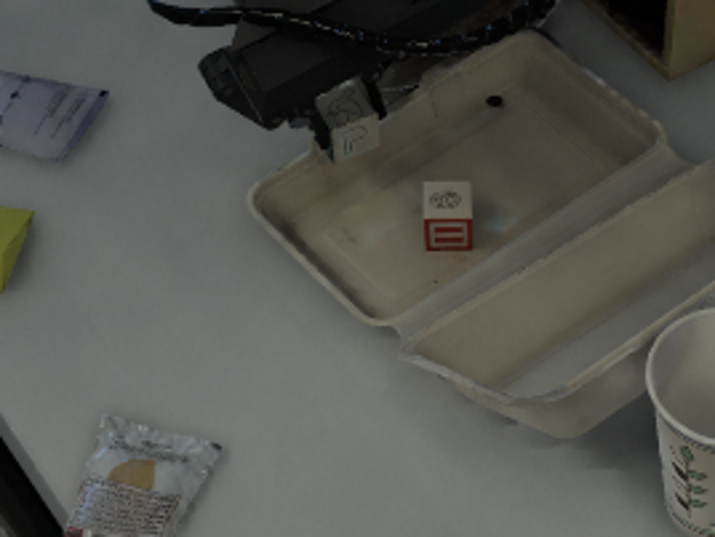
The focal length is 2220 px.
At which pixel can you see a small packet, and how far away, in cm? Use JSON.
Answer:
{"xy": [33, 121], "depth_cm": 143.0}

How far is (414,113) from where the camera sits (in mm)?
1395

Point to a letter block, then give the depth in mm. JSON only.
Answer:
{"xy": [337, 113], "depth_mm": 1314}

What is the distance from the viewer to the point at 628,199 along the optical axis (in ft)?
4.359

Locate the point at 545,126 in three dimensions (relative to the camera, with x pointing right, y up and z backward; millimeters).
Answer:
(120, 90, -1405)

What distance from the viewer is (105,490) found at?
4.062ft

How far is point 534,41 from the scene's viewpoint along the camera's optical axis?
4.665 ft

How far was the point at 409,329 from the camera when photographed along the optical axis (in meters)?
1.270

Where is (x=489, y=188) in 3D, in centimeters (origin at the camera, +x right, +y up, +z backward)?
(8.2, 5.0, -137.4)

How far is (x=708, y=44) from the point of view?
1423 millimetres

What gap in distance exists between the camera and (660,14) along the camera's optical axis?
144.8 centimetres

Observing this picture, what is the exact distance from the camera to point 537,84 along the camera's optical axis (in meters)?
1.427
